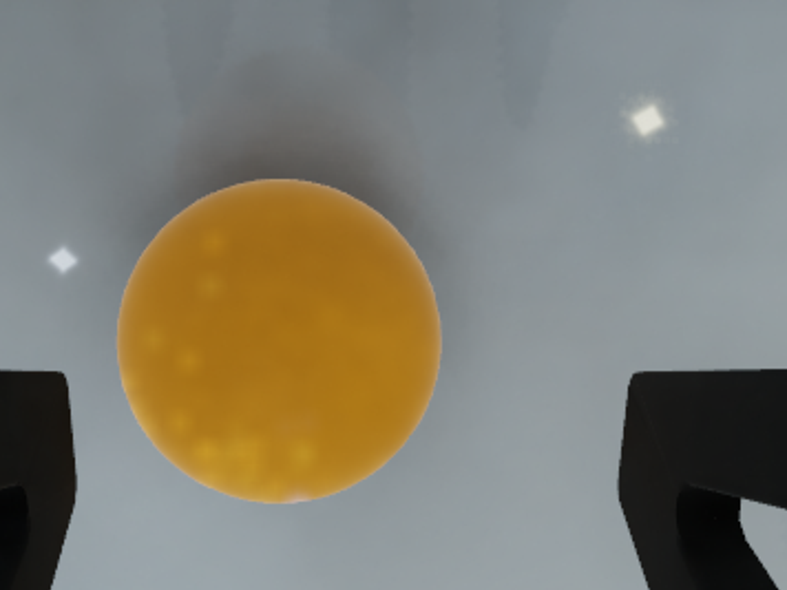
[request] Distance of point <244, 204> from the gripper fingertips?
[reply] Roughly 2.8 centimeters.
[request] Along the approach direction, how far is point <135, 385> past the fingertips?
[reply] Roughly 0.8 centimeters.
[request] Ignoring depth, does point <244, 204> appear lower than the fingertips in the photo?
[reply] No.
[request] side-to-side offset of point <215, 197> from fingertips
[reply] 1.5 centimeters left.
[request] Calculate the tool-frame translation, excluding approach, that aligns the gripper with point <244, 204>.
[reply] 1.2 centimeters left and 2.2 centimeters up.
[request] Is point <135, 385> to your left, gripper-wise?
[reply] Yes.
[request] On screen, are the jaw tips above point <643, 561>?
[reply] Yes.
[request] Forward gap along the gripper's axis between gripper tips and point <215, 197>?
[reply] Roughly 1.8 centimeters.
